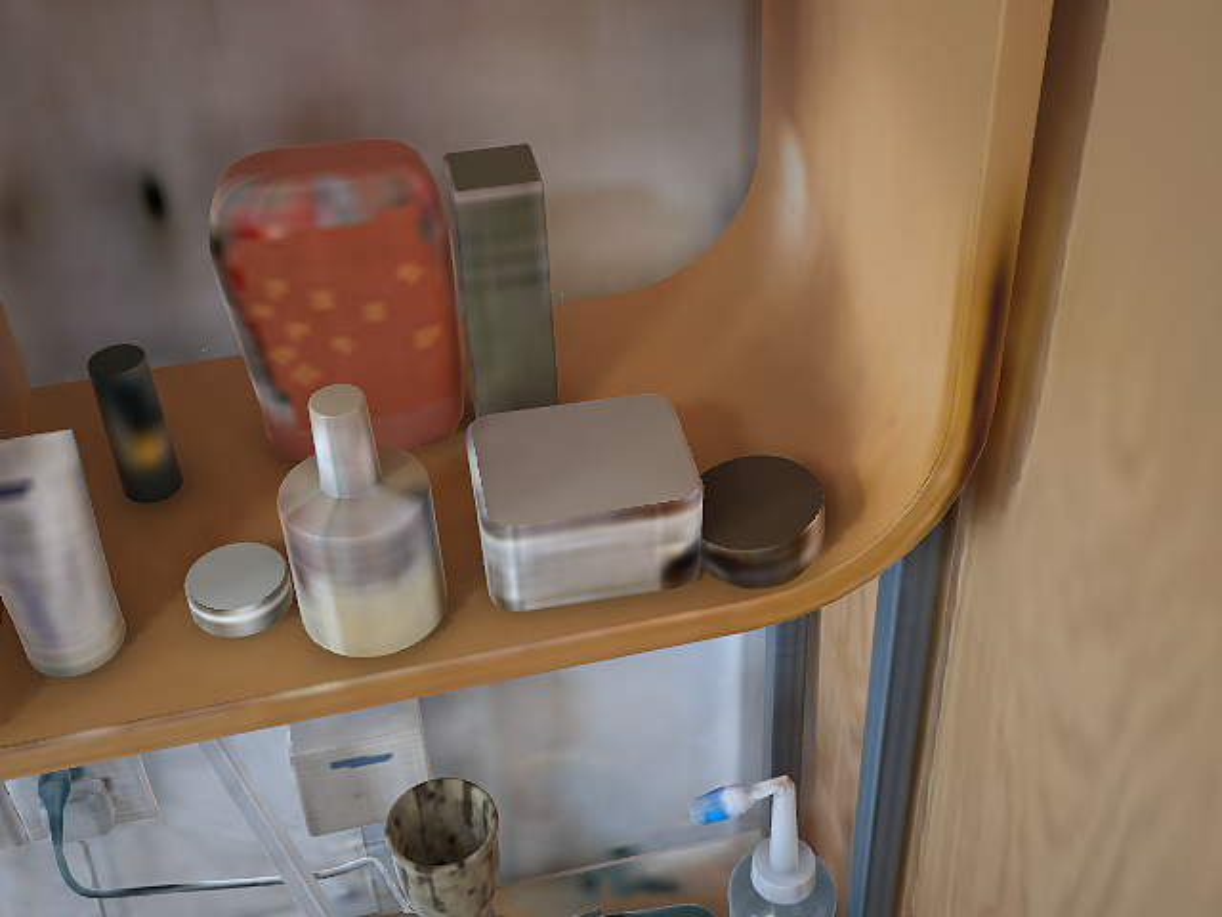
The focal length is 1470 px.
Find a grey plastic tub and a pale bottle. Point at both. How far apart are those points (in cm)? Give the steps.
Grey plastic tub: at (562, 522), depth ~ 58.4 cm
Pale bottle: at (344, 520), depth ~ 55.7 cm
Difference in the image plane ~ 8.2 cm
Depth difference = 58.4 - 55.7 = 2.7 cm
Total distance = sqrt(difference in the image plane**2 + depth difference**2) = sqrt(8.2**2 + 2.7**2) = 8.6 cm
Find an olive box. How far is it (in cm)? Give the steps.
Pixel: (516, 360)
Edge pixels: (458, 285), (549, 274)
Span in the image = sqrt((549 - 458)**2 + (285 - 274)**2) = 92 px
Actual span ~ 4.1 cm
Distance from the camera = focal length * actual span / span in the image = 1470 * 4.1 / 92 = 65.5 cm
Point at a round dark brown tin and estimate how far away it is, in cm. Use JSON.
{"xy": [774, 522], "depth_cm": 61.4}
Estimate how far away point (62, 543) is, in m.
0.564
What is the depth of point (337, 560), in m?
0.560
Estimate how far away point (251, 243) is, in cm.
61.9
